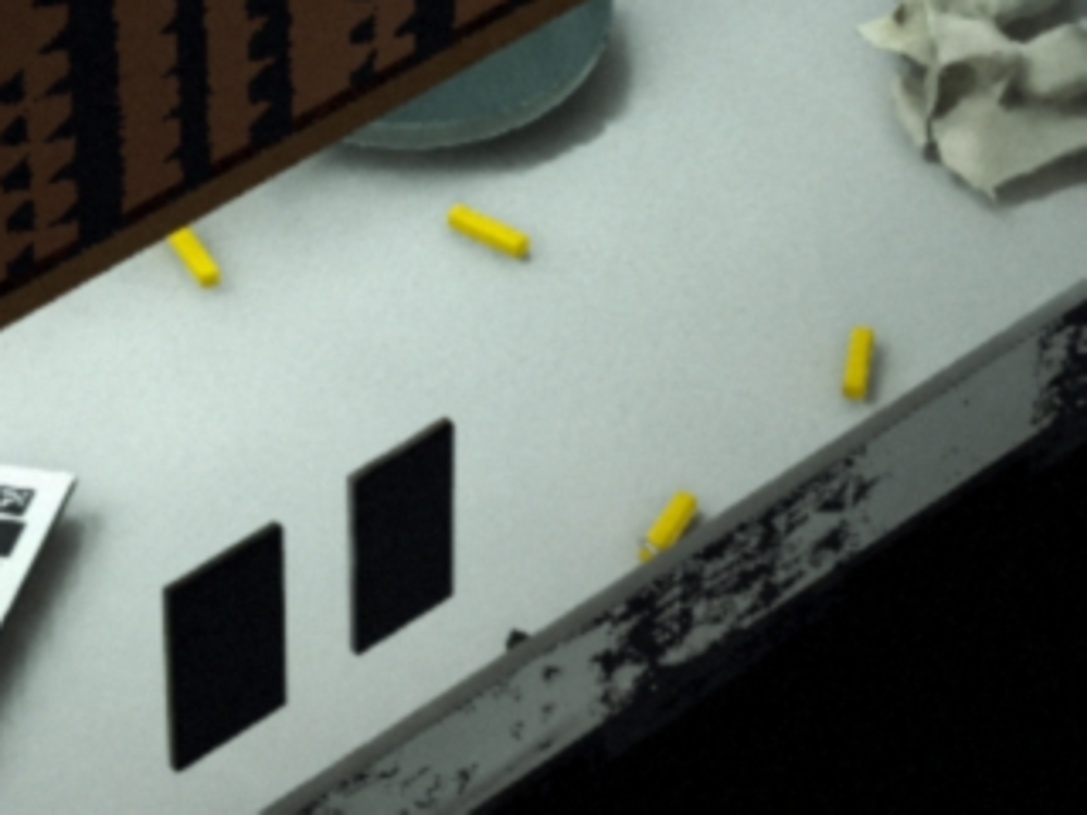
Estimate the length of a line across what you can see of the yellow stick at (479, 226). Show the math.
Physical size ≈ 5.5 cm
Edges: (448, 211), (527, 250)
Apparent size = sqrt((527 - 448)^2 + (250 - 211)^2) = 88 px
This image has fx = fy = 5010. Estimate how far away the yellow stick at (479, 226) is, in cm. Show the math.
Distance = focal length * physical size / apparent size = 5010 * 5.5 / 88 = 313.1 cm
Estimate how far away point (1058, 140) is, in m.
2.969
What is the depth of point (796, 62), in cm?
307.4
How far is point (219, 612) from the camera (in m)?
2.313
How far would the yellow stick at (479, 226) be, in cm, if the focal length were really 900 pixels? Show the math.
Distance = focal length * physical size / apparent size = 900 * 5.5 / 88 = 56.2 cm
